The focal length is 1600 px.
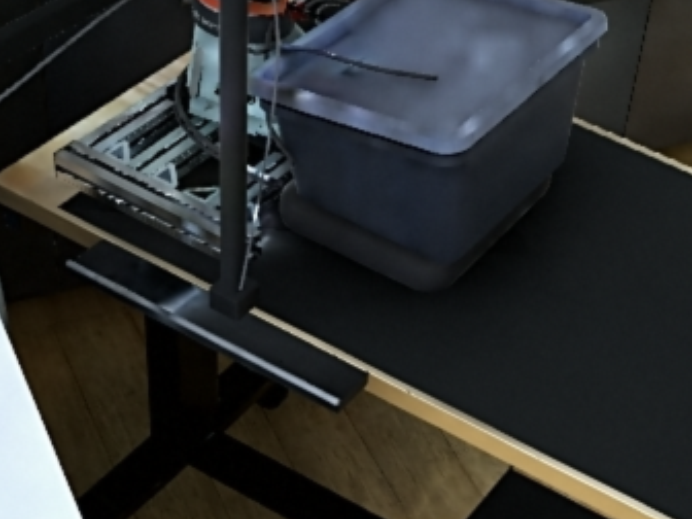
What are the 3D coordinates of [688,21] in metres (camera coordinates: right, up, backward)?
(0.724, 0.507, -3.339)

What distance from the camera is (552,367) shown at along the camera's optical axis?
6.126 feet

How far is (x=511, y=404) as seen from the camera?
181.9 centimetres

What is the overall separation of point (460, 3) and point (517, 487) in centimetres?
82.5

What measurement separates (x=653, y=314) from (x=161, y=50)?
1112 millimetres

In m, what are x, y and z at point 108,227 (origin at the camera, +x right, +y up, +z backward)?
(-0.285, 0.039, -2.029)

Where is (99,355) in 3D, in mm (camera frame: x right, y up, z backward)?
(-435, -172, -2994)

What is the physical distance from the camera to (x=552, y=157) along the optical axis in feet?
6.739

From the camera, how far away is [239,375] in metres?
2.813

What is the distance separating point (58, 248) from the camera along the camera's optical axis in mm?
2909

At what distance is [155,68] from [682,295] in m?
1.122

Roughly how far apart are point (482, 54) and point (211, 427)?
99.0 centimetres

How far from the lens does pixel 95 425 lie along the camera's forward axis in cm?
286.5

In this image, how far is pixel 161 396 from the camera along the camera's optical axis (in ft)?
8.504

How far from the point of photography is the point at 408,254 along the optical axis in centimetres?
193.7

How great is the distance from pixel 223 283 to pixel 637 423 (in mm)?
505

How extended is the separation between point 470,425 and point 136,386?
1.248 meters

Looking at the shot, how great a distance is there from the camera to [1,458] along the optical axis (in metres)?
1.588
